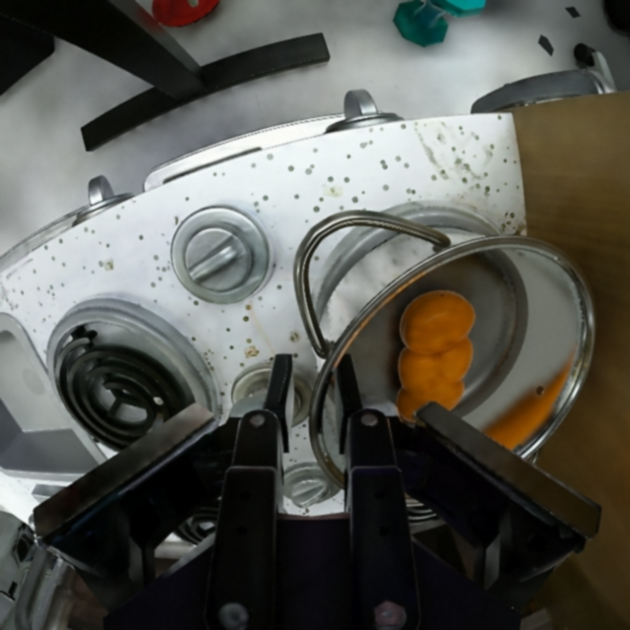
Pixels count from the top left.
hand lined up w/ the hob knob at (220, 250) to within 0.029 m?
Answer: no
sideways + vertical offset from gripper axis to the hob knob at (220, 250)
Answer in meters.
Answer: left: 0.043 m, up: 0.046 m
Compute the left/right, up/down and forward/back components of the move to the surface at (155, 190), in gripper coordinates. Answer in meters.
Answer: left: 0.084 m, up: 0.076 m, forward: 0.048 m
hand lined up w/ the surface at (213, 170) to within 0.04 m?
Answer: no
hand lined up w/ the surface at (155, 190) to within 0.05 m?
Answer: no
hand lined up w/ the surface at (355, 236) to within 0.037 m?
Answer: no
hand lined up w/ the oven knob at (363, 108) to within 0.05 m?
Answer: no
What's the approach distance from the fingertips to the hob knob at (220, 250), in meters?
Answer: about 0.029 m
